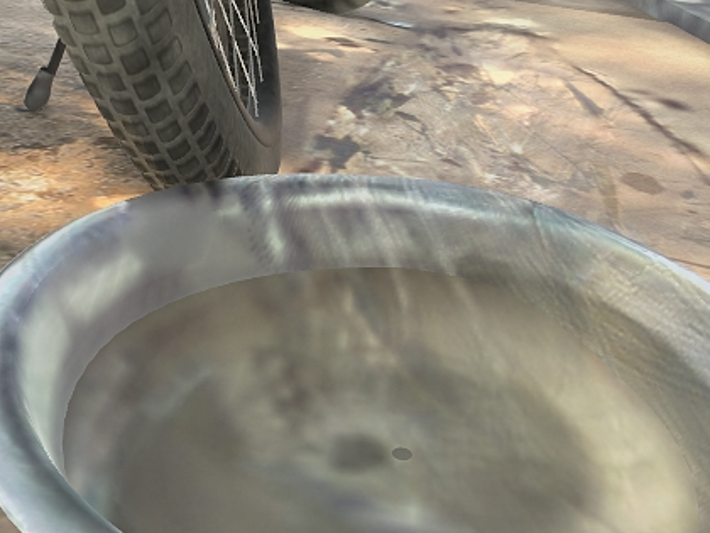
If you measured from the camera, would point 125,98 or point 220,168 be closer? Reply in plain English. In this photo, of point 125,98 and point 220,168, the one closer to the camera is point 125,98.
How distant is the black bicycle @ 188,104 from point 39,286? Measure in centimetres. Reply in plain English. From point 39,286 to the black bicycle @ 188,104 it is 13.2 centimetres.
What's the camera depth reading for point 164,371? Measure in centimetres. Reply in plain English. Seen from the camera, point 164,371 lies at a depth of 45.1 centimetres.
What depth would a depth sensor at the camera report for point 39,286? Measure in centimetres. Reply in plain English. The z-distance from the camera to point 39,286 is 39.3 centimetres.
How far off is the black bicycle @ 188,104 from whoever took this picture? Measure in centimetres. Reply in plain English. The distance from the camera to the black bicycle @ 188,104 comes out to 46.8 centimetres.
Can you measure point 220,168 to point 125,98? Measure in centimetres. Reply in plain English. Taking depth into account, point 220,168 and point 125,98 are 9.5 centimetres apart.
